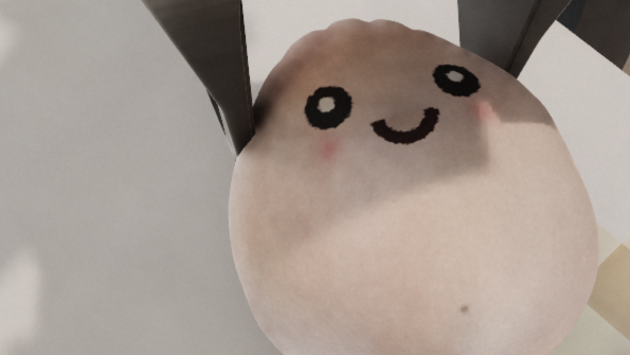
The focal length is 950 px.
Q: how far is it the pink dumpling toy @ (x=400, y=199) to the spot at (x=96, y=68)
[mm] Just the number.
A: 180
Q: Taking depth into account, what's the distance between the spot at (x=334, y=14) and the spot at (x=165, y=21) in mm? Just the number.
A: 189
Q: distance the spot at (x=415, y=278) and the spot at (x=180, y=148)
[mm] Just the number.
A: 149
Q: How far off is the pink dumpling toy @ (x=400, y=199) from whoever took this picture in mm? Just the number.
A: 205
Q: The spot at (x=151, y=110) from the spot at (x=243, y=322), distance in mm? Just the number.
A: 87
